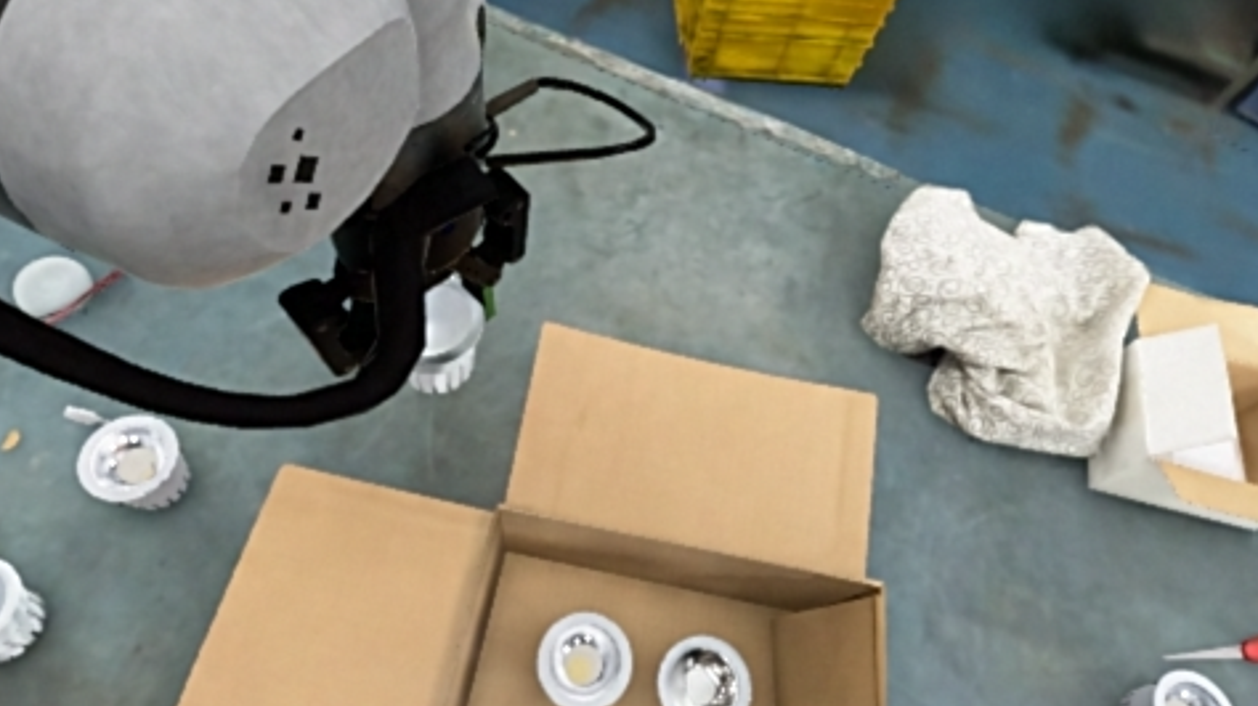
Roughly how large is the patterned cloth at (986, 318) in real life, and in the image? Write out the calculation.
Physical size ≈ 23.0 cm
Opposite edges: (873, 289), (1122, 353)
Size in pixels = sqrt((1122 - 873)^2 + (353 - 289)^2) = 257 px
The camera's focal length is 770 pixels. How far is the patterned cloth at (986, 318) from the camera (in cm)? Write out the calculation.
Distance from the camera = focal length * physical size / size in pixels = 770 * 23.0 / 257 = 68.9 cm
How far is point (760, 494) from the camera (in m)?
0.511
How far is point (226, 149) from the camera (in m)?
0.180
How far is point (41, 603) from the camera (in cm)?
55.0
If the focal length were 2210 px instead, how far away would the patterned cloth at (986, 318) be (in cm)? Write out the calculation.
Distance from the camera = focal length * physical size / size in pixels = 2210 * 23.0 / 257 = 197.8 cm
